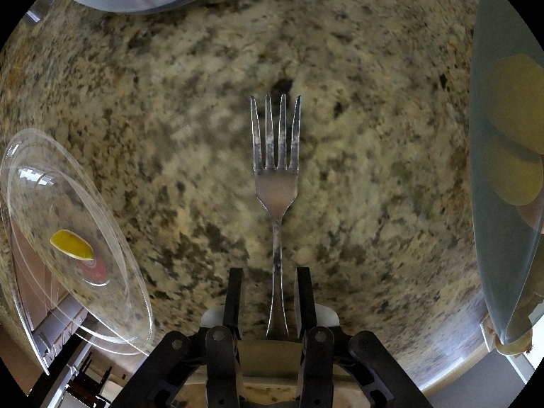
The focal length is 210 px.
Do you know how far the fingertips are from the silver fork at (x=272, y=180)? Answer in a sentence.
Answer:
Right now, the silver fork is 57 mm from the gripper tips.
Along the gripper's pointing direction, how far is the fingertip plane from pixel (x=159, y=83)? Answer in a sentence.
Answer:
The along-axis distance from the fingertips to pixel (x=159, y=83) works out to 54 mm.
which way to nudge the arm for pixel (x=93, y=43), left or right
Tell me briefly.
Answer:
Pixel (x=93, y=43) is positioned to the gripper's left.
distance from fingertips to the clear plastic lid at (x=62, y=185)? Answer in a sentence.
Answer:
The clear plastic lid at (x=62, y=185) is located 196 mm from the end effector's fingertips.
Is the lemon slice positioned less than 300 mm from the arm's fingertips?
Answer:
yes
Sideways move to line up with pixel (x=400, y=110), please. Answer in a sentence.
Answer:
The sideways correction needed to align the end effector with pixel (x=400, y=110) is 84 mm right.
